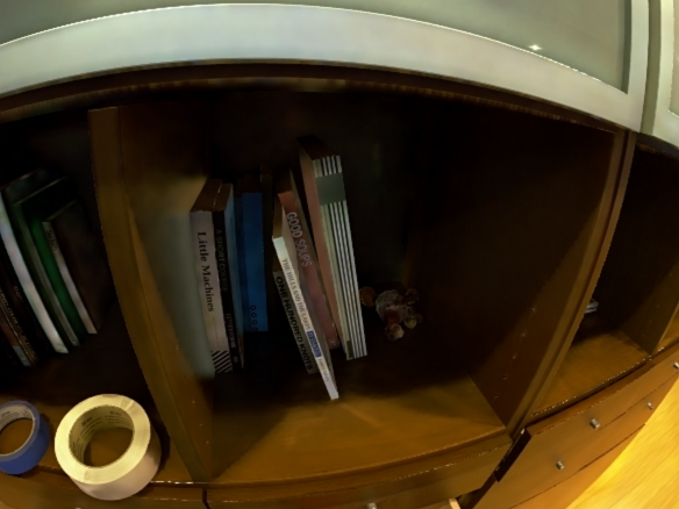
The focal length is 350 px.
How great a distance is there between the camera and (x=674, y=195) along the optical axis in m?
0.382

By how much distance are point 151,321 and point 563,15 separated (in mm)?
312

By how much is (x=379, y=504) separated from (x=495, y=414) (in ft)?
0.581

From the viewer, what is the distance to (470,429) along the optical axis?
349 mm

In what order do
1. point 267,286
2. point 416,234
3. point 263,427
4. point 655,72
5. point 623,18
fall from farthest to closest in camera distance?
point 416,234, point 267,286, point 263,427, point 655,72, point 623,18

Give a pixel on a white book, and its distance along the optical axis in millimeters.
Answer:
(326,365), 363 millimeters

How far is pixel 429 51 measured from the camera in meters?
0.137

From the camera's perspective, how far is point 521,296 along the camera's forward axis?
336 millimetres

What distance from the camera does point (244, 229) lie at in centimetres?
42.6

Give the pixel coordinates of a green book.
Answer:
[49,194]

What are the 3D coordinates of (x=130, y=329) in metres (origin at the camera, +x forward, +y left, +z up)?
(0.184, 0.128, -0.047)

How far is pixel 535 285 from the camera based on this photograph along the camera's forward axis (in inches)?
12.39

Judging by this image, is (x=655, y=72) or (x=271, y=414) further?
(x=271, y=414)

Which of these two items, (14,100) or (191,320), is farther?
(191,320)

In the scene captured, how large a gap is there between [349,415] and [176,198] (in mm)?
293

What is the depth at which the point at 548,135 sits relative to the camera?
278 millimetres

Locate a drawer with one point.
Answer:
(424, 488)

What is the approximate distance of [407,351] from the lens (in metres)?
0.476

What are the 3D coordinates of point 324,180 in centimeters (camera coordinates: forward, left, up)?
(34.2, 1.4, 7.4)

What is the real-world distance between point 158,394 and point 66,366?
0.307 metres
